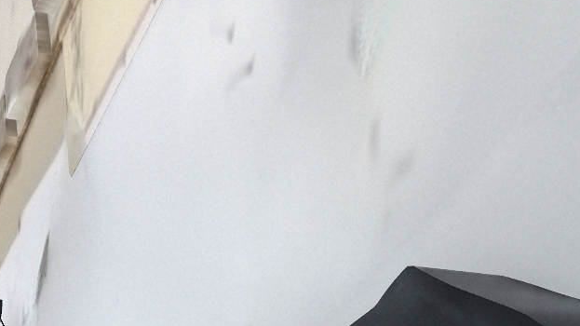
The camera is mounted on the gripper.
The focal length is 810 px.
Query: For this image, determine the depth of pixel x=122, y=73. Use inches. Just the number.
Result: 30.4
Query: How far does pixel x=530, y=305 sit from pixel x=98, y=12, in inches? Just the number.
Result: 27.5
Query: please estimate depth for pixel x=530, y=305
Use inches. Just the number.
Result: 10.2
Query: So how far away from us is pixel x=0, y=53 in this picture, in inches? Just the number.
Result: 50.2
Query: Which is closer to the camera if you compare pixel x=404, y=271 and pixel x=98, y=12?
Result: pixel x=404, y=271
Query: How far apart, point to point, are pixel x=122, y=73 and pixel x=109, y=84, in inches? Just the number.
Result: 1.3
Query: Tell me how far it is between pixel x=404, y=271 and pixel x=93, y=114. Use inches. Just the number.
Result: 22.6
